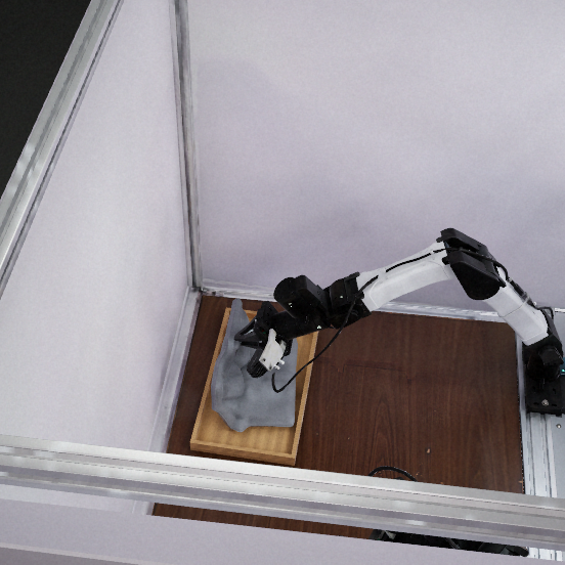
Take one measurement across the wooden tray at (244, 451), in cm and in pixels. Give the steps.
Real size: about 20.2 cm
Opposite edges: (193, 443), (294, 459)
Size in pixels = sqrt((294 - 193)^2 + (459 - 443)^2) = 102 px
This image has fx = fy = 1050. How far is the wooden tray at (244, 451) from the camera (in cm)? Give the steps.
Depth = focal length * real size / size in pixels = 1050 * 20.2 / 102 = 207.9 cm
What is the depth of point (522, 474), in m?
2.048
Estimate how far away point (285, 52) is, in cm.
198.9
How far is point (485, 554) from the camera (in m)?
0.818
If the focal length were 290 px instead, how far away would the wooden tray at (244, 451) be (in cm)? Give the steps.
Depth = focal length * real size / size in pixels = 290 * 20.2 / 102 = 57.4 cm
